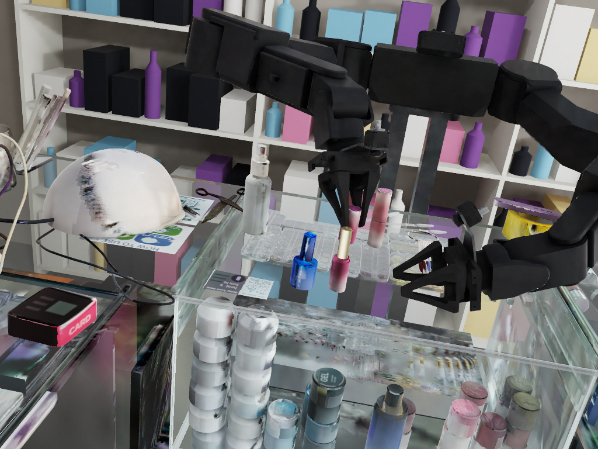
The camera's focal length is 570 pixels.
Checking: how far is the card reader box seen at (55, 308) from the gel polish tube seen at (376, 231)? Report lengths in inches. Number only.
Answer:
20.1
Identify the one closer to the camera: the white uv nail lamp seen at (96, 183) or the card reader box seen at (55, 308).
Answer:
card reader box
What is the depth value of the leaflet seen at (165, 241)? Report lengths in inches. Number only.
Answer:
34.9
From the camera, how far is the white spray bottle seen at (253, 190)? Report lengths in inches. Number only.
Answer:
35.8
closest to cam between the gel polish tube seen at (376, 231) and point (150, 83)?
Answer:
gel polish tube seen at (376, 231)
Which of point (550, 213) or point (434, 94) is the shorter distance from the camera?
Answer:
point (550, 213)
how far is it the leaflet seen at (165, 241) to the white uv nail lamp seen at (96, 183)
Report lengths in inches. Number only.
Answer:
5.4
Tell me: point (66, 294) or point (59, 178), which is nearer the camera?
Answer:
point (66, 294)
